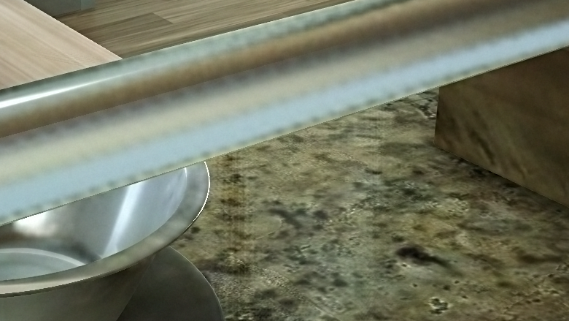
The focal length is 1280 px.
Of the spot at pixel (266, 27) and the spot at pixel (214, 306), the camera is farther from the spot at pixel (214, 306).
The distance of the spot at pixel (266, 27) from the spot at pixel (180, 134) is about 2.5 cm.
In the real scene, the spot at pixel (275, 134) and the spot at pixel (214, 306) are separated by 25.2 cm, point to point.
